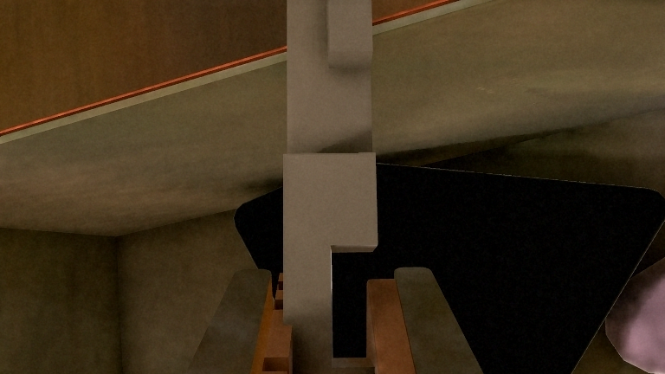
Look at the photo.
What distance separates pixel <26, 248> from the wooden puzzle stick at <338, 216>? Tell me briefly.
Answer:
Looks like 164 millimeters.
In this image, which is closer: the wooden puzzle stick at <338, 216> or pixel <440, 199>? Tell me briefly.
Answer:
Going with the wooden puzzle stick at <338, 216>.
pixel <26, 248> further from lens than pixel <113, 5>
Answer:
no
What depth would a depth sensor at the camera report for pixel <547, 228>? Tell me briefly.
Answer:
About 157 millimeters from the camera.
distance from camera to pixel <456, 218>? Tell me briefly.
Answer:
Approximately 164 millimeters.
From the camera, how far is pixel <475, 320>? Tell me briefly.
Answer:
Roughly 159 millimeters.
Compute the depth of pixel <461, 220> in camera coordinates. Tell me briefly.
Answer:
Looks like 163 millimeters.
